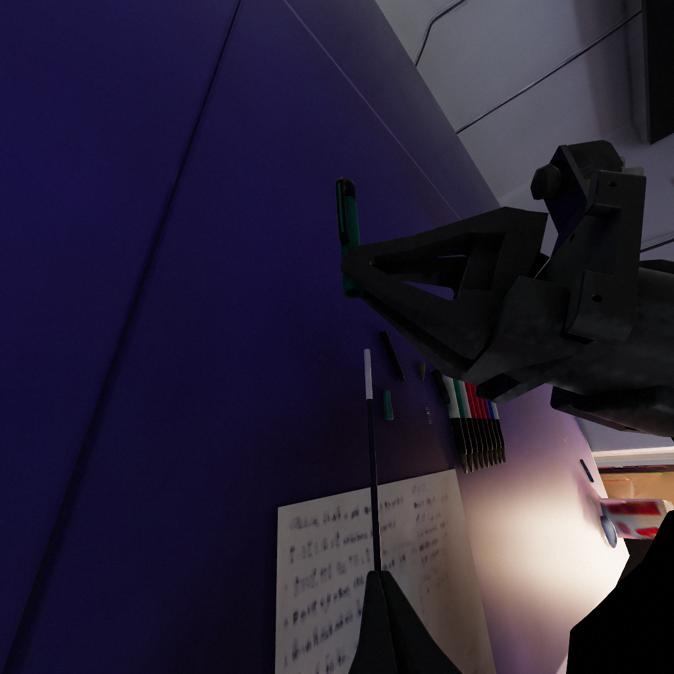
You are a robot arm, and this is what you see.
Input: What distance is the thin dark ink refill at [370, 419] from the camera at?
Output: Close to 12.7 centimeters.
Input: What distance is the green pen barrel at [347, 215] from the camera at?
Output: Close to 16.8 centimeters.
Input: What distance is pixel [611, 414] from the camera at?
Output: Close to 11.5 centimeters.
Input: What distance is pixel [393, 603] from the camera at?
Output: Close to 8.3 centimeters.
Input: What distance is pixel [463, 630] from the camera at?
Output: Close to 23.1 centimeters.
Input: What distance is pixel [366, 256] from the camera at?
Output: Close to 15.0 centimeters.
